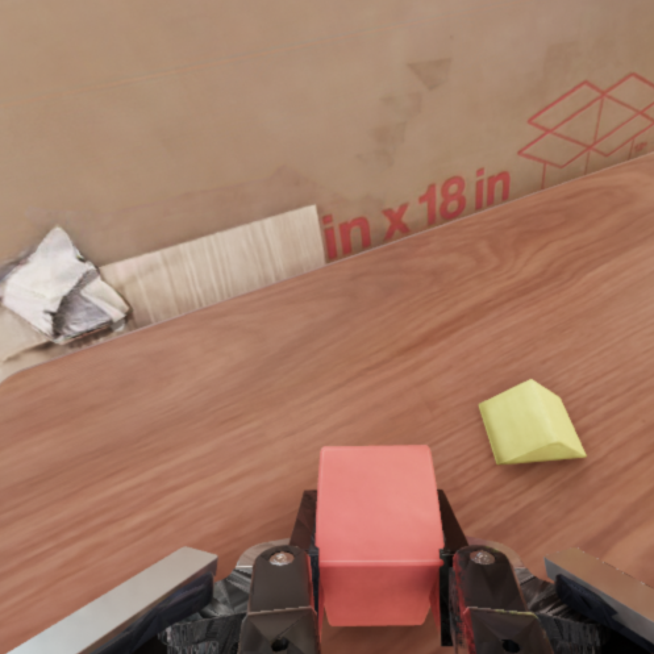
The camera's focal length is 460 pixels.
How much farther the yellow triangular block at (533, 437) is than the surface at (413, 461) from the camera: 7.0 cm.
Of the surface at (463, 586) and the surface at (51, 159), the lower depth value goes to the surface at (463, 586).
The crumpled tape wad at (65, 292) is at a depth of 24.4 cm.
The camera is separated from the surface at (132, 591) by 8.8 cm.
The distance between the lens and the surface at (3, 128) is 20.6 cm.
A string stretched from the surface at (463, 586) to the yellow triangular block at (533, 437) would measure 11.9 cm.
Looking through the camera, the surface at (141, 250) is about 25.8 cm away.
